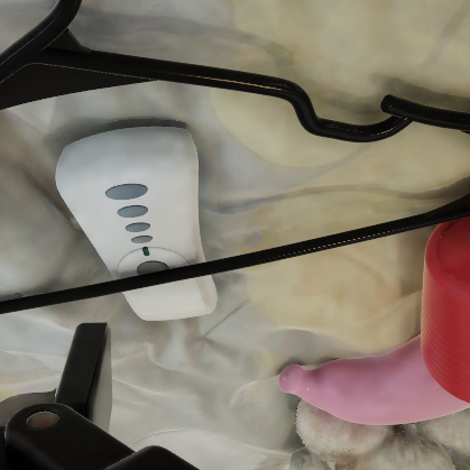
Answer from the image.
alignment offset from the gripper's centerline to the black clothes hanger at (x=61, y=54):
Left 6 centimetres, up 6 centimetres
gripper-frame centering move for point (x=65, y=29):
Left 6 centimetres, up 7 centimetres
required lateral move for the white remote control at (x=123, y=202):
Left
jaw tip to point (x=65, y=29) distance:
12 centimetres
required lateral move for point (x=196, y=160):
Left
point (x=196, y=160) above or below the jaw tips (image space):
Above
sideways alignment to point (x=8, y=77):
Left 8 centimetres
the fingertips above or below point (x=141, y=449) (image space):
Above
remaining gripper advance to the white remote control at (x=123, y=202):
13 centimetres
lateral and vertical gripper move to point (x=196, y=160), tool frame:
Left 1 centimetre, up 2 centimetres
